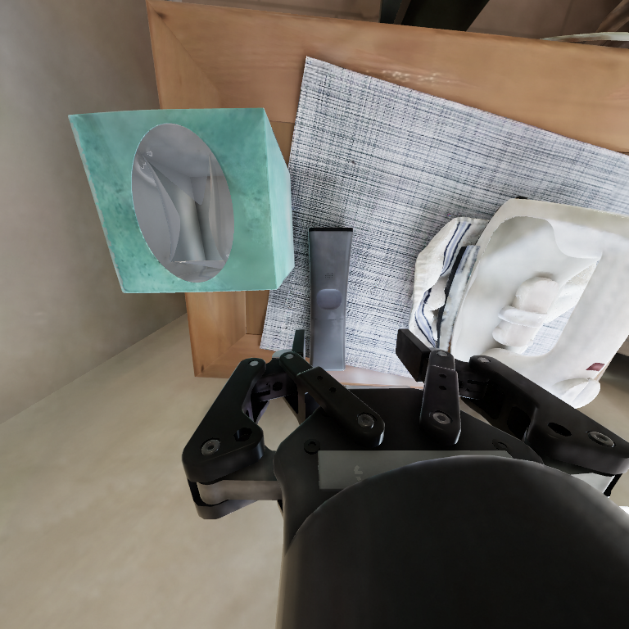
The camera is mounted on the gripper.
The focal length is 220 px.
nearer of the dark gray remote control seen at <325, 275> and the teal tissue box seen at <206, 166>: the teal tissue box
the surface at <368, 117> z-depth: 22.9 cm
distance camera to the surface at <622, 91>: 22.5 cm
